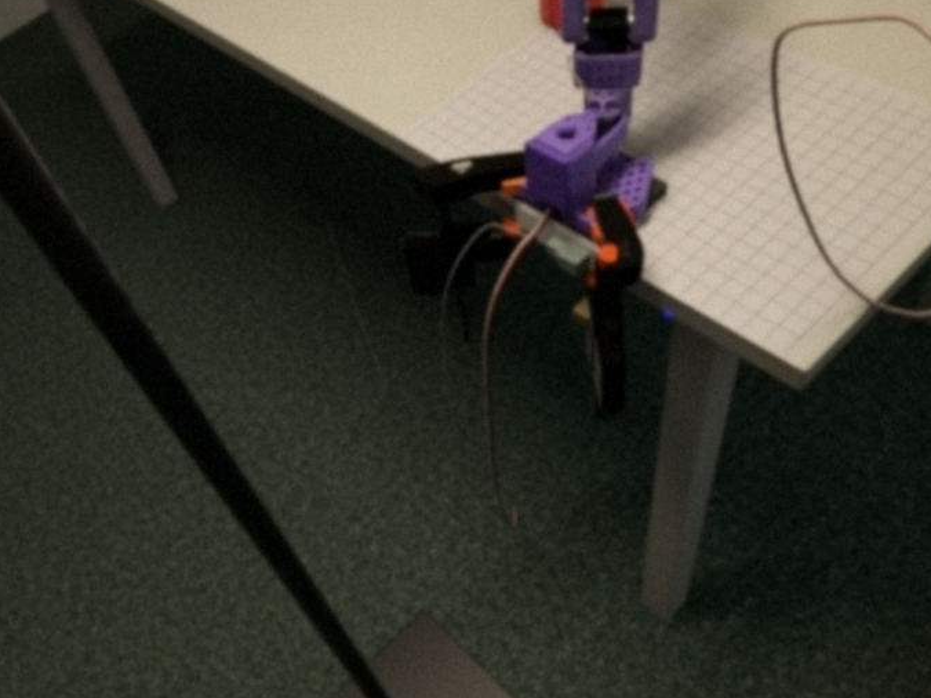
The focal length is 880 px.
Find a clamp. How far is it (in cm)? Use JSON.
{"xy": [505, 168], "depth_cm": 72.1}
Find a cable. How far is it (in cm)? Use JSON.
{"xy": [513, 260], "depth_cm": 73.8}
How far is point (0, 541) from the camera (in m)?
1.558
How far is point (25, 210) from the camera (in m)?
0.363
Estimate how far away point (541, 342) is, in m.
1.568
